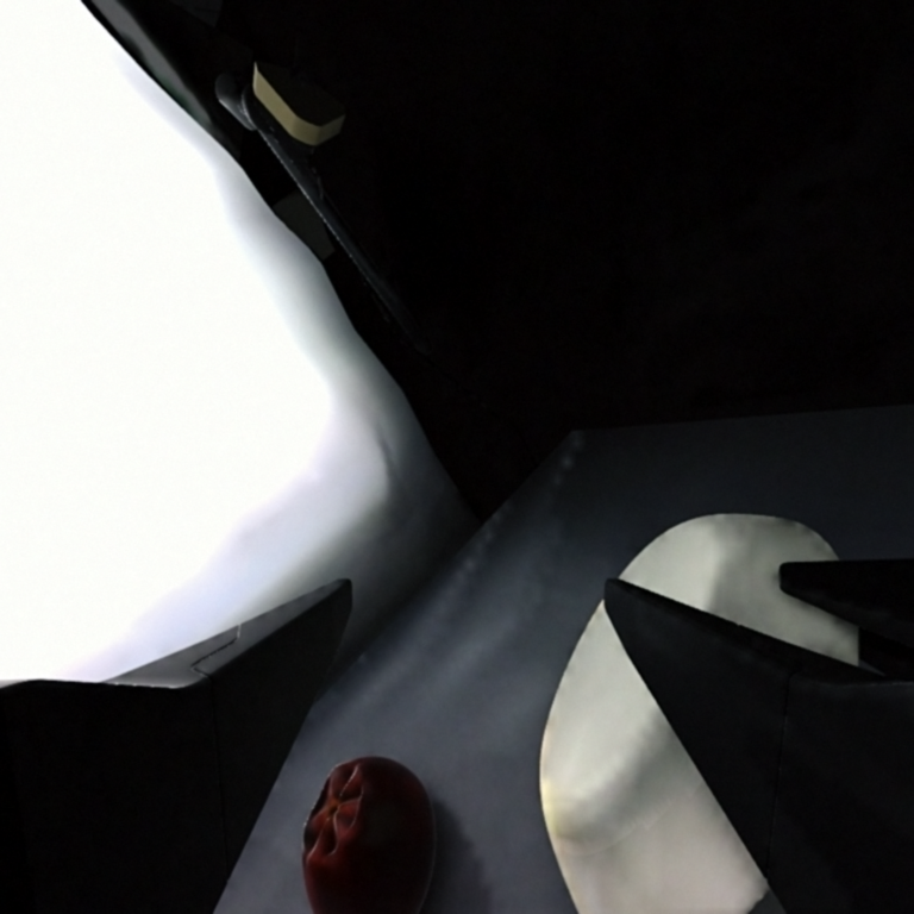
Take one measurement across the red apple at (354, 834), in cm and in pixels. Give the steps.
Physical span ~ 7.8 cm
Endpoints: (303, 834), (435, 834)
Span in pixels = 435 - 303 = 132 px
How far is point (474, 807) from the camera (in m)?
0.212
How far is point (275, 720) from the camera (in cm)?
6.3
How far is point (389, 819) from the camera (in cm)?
17.6
